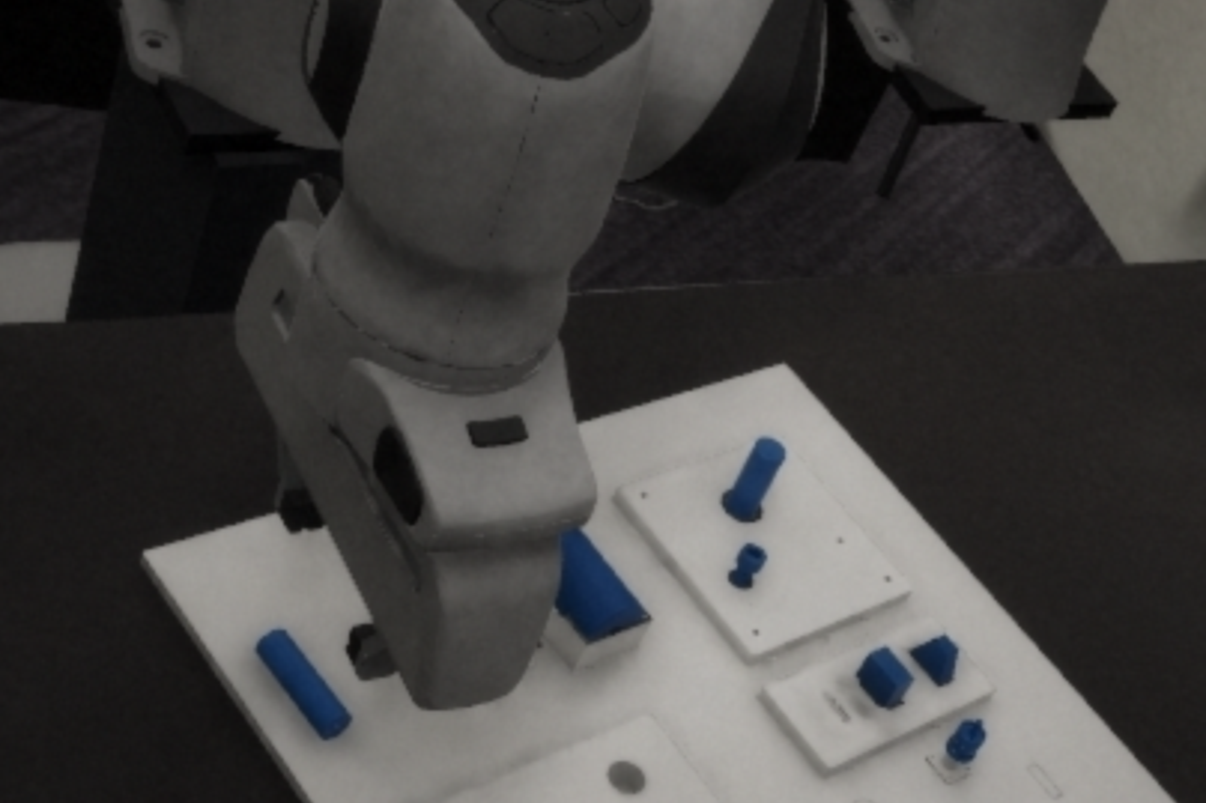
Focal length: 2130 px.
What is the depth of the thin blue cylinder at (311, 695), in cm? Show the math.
Real size ≈ 5.2 cm
Endpoints: (265, 635), (341, 734)
Size in pixels = √((341 - 265)² + (734 - 635)²) = 125 px
Distance = focal length × real size / size in pixels = 2130 × 5.2 / 125 = 88.6 cm
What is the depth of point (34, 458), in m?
0.923
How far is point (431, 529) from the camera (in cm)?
69.4
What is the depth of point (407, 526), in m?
0.706
